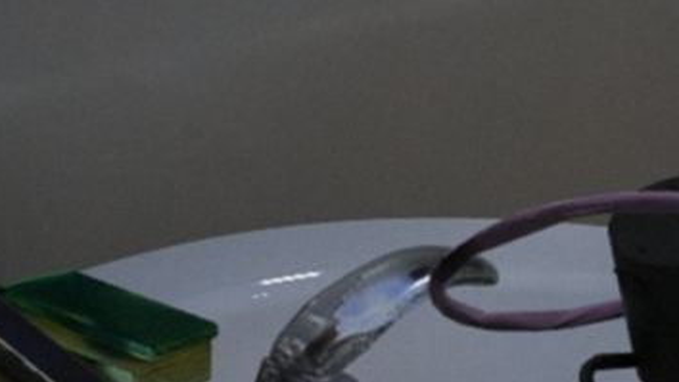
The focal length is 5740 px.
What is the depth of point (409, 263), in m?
2.539
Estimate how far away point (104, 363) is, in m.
2.659
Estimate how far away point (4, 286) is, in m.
2.717
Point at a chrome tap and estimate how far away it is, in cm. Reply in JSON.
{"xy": [363, 292], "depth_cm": 252.9}
